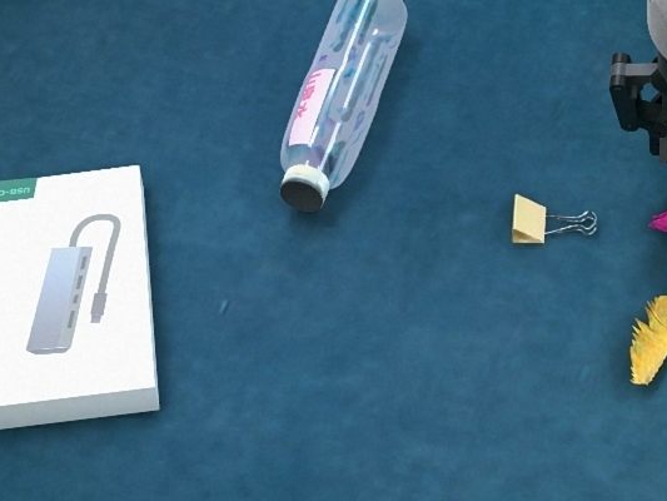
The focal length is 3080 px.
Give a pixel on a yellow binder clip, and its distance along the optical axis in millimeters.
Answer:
[531,232], 2055 millimeters

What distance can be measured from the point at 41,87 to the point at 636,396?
500mm

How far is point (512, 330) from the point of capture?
2.01m

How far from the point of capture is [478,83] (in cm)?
215.6

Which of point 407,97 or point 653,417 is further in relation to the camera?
point 407,97

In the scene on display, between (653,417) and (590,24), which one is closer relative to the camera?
(653,417)

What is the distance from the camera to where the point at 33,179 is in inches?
82.45

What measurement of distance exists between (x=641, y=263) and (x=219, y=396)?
0.29 m

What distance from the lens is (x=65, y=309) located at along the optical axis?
6.626ft

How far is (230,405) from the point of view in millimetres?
1992

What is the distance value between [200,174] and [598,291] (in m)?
0.29

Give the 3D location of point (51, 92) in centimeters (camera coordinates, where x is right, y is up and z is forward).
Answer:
(-19.9, 11.2, 218.1)

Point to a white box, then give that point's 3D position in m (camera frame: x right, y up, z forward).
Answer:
[71,273], at (-0.173, -0.015, 2.039)

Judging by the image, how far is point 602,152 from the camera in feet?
6.91

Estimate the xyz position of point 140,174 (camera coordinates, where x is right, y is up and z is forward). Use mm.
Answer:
(-131, 52, 2102)

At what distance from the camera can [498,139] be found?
2121 millimetres

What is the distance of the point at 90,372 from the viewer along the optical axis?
6.512 feet

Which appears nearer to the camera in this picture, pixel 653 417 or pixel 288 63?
pixel 653 417

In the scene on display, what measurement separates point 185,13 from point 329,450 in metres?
0.41

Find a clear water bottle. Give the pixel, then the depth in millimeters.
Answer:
(347,50), 2112 millimeters
